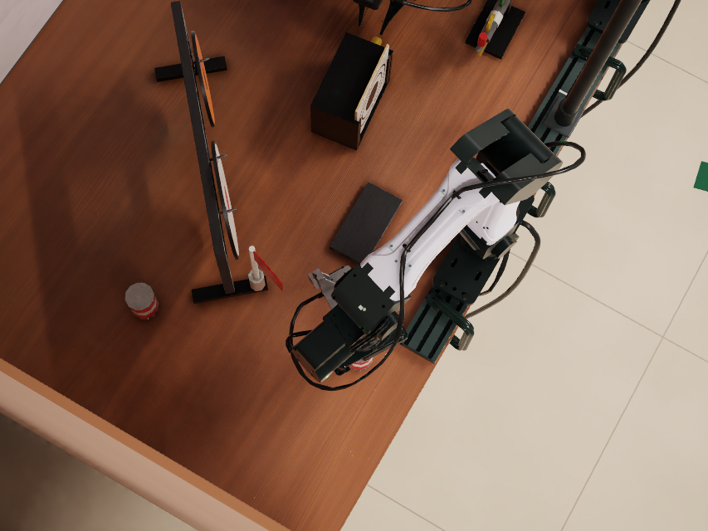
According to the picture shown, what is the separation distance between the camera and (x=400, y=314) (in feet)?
4.634

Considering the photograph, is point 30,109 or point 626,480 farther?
point 626,480

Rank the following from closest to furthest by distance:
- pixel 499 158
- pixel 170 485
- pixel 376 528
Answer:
pixel 170 485, pixel 499 158, pixel 376 528

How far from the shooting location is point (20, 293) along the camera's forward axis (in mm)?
1770

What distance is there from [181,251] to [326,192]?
239 mm

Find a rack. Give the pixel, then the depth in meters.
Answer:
(164, 72), 1.870 meters

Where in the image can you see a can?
[148,309]

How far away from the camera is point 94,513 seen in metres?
2.440

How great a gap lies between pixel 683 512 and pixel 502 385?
451 millimetres

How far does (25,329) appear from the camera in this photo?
1.753 meters

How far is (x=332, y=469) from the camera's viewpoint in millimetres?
1703

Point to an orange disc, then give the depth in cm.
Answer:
(197, 52), 168.7 cm

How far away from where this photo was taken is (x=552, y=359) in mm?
2561

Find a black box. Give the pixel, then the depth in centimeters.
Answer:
(334,120), 178.1 centimeters

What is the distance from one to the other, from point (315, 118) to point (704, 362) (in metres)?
1.196

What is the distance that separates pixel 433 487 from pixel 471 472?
8.6 centimetres

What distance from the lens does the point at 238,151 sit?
184.7 cm

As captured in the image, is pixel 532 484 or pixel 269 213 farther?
pixel 532 484

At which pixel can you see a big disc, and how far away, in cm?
[227, 216], 161.0 cm

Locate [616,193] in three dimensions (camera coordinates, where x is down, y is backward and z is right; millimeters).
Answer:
(-161, -2679, 588)

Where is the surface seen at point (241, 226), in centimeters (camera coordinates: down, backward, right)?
(-6.0, -181.0, -17.0)

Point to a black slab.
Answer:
(355, 246)

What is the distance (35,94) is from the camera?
6.127ft
